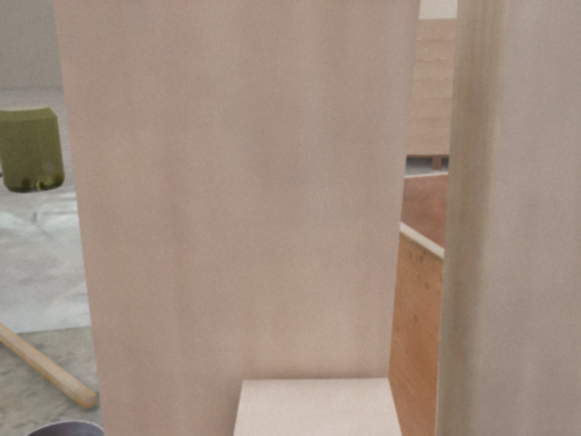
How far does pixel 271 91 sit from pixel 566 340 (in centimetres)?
5.4

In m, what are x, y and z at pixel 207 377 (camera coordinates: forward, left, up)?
(0.094, 0.012, -0.023)

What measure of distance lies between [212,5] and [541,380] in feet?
0.228

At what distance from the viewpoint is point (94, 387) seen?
71.9 cm

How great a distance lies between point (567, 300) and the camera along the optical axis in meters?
0.089

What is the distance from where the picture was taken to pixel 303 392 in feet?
0.296

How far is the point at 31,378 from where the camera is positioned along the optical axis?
0.742 metres

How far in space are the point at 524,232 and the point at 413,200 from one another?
570mm

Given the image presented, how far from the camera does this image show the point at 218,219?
87 millimetres

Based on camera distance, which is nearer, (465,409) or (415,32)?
(415,32)

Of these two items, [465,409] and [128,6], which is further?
[465,409]

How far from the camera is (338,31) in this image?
79 millimetres

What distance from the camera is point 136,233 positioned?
0.088 meters

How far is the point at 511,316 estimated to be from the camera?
0.090 meters

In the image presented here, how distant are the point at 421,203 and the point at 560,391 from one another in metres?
0.568

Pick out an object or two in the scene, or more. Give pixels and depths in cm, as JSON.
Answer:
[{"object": "thin wooden stick", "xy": [67, 380], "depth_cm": 71.0}]

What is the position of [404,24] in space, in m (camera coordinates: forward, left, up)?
(0.079, -0.014, 0.024)
